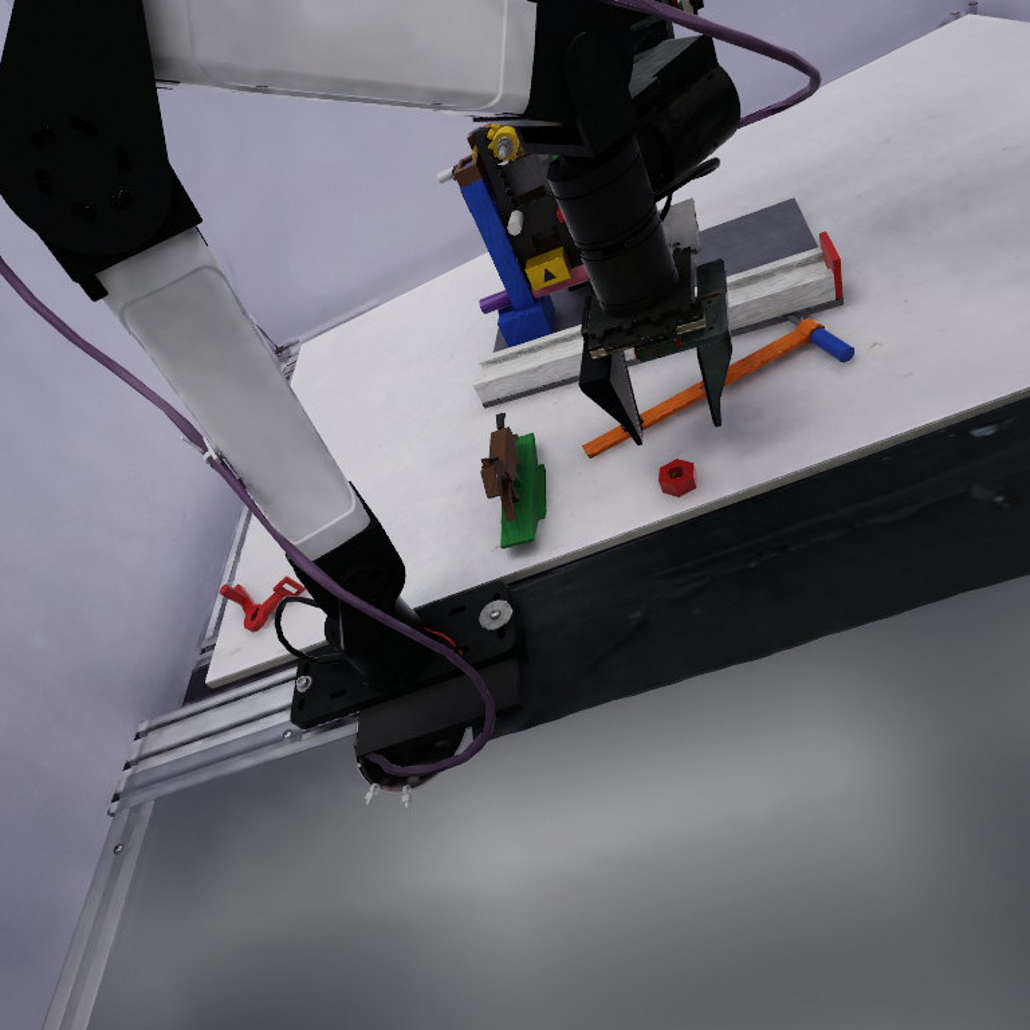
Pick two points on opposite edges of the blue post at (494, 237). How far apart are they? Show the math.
Physical size ≈ 15.2 cm
Endpoints: (476, 181), (519, 311)
Apparent size = sqrt((519 - 476)^2 + (311 - 181)^2) = 137 px
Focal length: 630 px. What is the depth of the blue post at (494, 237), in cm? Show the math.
Distance = focal length * physical size / apparent size = 630 * 15.2 / 137 = 69.9 cm
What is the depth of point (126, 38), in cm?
24.0
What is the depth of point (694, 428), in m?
0.568
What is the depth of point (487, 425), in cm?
71.3
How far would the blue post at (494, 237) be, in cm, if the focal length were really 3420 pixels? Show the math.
Distance = focal length * physical size / apparent size = 3420 * 15.2 / 137 = 379.4 cm
